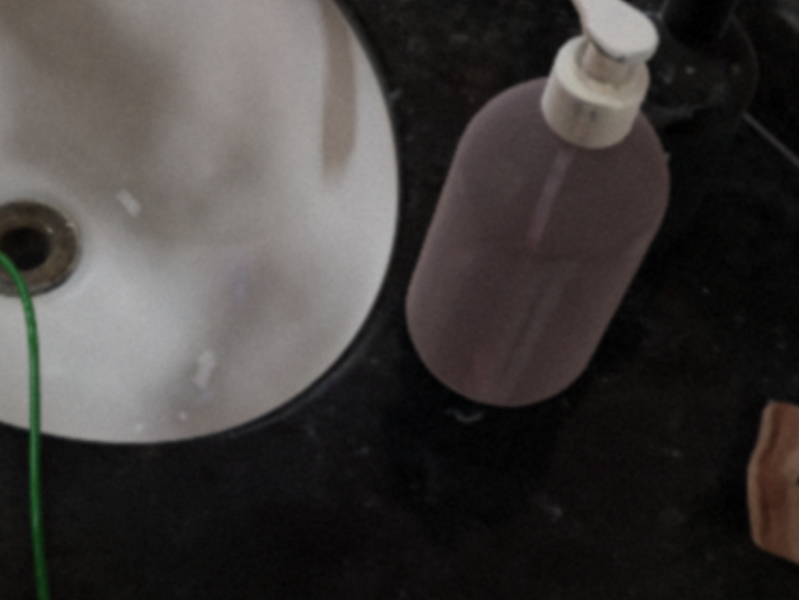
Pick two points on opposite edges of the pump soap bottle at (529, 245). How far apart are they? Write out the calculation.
Real span ≈ 6.9 cm
Edge pixels: (436, 212), (629, 281)
Span in pixels = √((629 − 436)² + (281 − 212)²) = 205 px
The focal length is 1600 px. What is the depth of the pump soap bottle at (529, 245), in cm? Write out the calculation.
Distance = focal length × real span ÷ span in pixels = 1600 × 6.9 ÷ 205 = 53.9 cm
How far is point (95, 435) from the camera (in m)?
0.714
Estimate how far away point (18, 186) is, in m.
0.820
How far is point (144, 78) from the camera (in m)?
0.831
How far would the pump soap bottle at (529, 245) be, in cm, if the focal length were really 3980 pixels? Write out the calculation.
Distance = focal length × real span ÷ span in pixels = 3980 × 6.9 ÷ 205 = 134.0 cm
